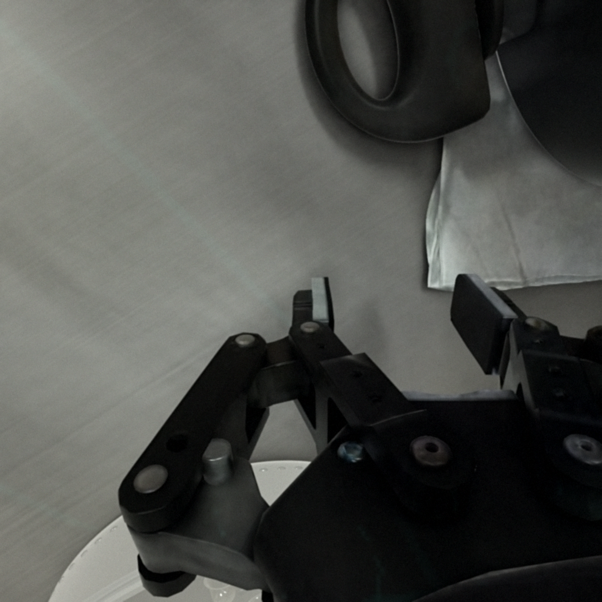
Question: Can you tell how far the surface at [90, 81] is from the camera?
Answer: 142 millimetres.

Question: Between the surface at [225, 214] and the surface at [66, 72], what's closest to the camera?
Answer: The surface at [66, 72].

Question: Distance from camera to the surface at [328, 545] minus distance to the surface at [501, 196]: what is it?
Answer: -136 millimetres.

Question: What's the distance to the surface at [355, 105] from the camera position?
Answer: 157 millimetres.

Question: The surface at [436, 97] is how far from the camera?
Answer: 156 millimetres.

